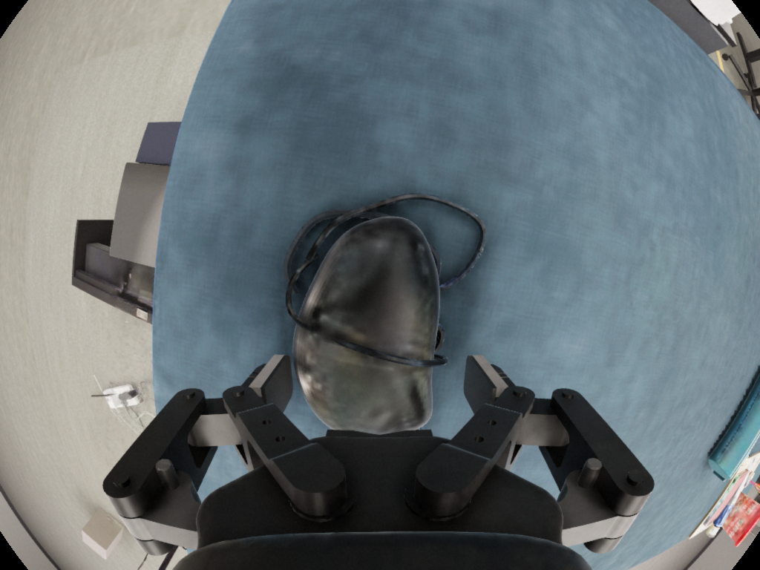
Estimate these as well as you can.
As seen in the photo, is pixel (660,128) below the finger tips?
no
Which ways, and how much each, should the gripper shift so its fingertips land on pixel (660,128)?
right: 20.8 centimetres, then up: 15.8 centimetres, then forward: 1.6 centimetres
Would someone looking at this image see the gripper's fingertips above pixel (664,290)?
no
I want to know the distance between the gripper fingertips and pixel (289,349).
~5.0 centimetres
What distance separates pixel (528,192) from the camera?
~15.1 centimetres
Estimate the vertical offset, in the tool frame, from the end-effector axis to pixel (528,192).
up: 9.1 centimetres
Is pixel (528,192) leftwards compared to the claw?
no
